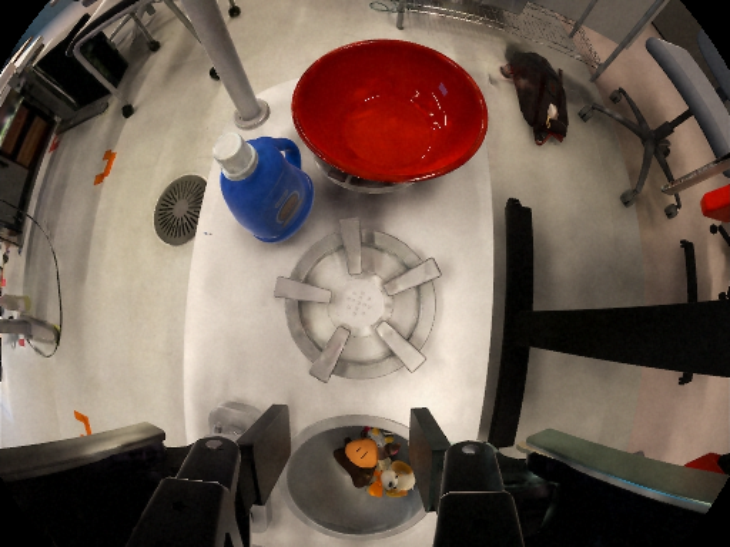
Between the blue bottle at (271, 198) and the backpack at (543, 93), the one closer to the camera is the blue bottle.
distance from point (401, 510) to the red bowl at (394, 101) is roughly 17 in
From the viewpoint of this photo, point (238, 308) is 10 in away.
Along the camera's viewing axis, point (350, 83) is 9 in out.
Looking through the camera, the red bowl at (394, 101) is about 10 in away.
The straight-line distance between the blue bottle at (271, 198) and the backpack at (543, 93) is 39 in.
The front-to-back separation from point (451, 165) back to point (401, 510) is 2 in.
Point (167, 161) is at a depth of 29 in.
